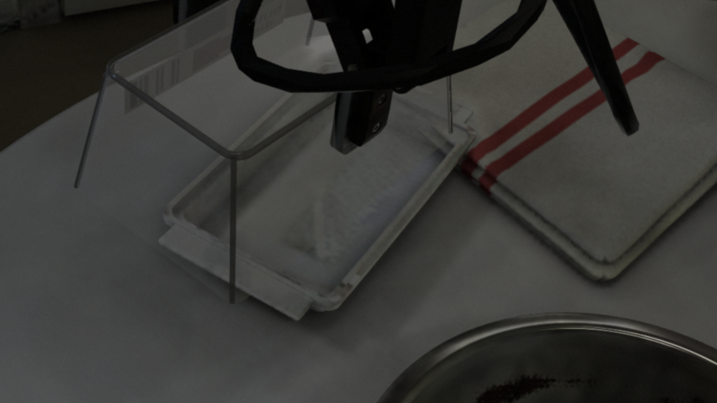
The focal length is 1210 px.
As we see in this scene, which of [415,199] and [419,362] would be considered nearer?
[419,362]

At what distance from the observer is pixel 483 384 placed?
0.477 meters

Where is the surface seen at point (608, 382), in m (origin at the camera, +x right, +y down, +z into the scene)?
(0.102, 0.074, 0.491)

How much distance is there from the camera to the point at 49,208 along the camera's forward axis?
0.594m

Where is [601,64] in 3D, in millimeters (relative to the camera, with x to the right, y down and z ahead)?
(58, -33, 289)

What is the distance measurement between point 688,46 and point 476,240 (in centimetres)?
23.8

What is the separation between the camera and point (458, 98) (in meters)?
0.667

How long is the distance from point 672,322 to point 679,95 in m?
0.146

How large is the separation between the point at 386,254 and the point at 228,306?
0.283ft

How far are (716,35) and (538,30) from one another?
13.8cm

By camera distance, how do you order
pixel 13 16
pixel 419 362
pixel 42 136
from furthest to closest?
pixel 13 16 → pixel 42 136 → pixel 419 362

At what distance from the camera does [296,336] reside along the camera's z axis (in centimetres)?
55.7

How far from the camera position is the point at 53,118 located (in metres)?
0.640

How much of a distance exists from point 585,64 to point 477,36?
0.212 ft

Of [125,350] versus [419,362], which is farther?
[125,350]

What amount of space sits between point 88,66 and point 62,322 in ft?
4.269

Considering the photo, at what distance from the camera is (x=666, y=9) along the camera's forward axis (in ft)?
2.583

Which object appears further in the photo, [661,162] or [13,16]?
[13,16]

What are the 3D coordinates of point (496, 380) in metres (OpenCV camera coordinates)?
(0.055, 0.071, 0.479)

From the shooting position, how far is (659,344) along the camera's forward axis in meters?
0.481

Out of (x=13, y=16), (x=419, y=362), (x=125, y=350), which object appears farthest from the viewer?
(x=13, y=16)

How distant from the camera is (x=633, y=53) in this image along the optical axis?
697 mm

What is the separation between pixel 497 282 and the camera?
59.7cm
